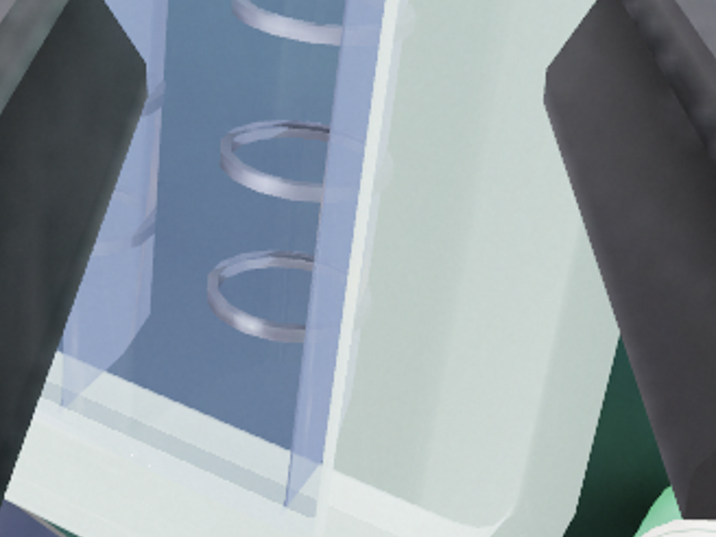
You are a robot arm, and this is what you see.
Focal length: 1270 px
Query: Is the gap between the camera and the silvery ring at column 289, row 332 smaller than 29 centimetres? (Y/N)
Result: Y.
